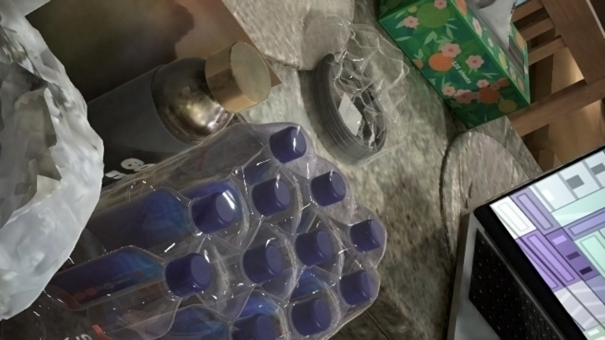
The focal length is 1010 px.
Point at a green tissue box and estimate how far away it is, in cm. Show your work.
Location: (432, 35)
Opposite edges: (425, 77), (490, 22)
Size in the image = sqrt((490 - 425)^2 + (77 - 22)^2) = 85 px
Actual size: about 10.8 cm
Distance from the camera = focal length * actual size / size in the image = 1010 * 10.8 / 85 = 128.3 cm
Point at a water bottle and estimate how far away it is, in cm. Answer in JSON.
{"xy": [102, 315], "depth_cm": 70.5}
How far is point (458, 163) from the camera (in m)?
1.283
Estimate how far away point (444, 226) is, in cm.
119.4
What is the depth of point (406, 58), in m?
1.271
